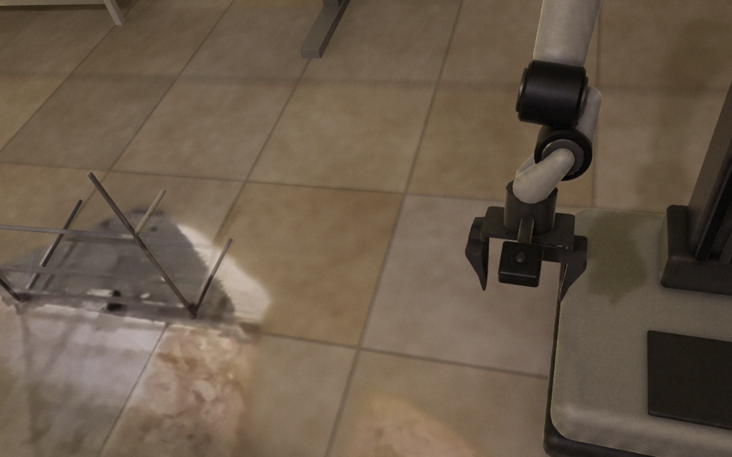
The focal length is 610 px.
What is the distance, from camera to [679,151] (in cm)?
150.7

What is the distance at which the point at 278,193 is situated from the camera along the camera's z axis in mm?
1642

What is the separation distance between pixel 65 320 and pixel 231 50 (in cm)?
113.6

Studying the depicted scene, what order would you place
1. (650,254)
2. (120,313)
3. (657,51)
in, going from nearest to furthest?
(650,254) → (120,313) → (657,51)

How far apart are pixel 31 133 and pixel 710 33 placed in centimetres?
216.4

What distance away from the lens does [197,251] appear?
5.079 feet

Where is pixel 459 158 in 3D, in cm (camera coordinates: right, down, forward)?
(24.9, -18.6, 161.7)

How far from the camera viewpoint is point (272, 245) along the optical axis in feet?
4.991

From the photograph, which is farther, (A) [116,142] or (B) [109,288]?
(A) [116,142]

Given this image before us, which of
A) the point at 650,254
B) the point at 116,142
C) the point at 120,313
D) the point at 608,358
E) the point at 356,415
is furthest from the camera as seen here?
the point at 116,142

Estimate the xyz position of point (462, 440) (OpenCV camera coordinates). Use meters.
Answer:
(0.180, 0.395, 1.125)

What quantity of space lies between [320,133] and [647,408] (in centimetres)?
116.6

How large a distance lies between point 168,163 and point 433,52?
904mm

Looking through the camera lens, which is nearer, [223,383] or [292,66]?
[223,383]

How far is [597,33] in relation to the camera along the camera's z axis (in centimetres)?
188.4

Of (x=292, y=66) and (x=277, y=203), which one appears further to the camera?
(x=292, y=66)

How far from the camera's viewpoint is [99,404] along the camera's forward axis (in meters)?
1.301

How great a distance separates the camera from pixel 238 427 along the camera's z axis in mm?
1214

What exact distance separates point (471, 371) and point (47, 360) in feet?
3.164

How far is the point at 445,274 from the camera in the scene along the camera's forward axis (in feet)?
4.519

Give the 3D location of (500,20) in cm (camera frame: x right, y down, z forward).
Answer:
(44.9, -69.4, 201.7)

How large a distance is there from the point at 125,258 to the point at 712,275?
1.327 meters

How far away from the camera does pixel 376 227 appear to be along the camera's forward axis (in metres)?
1.505
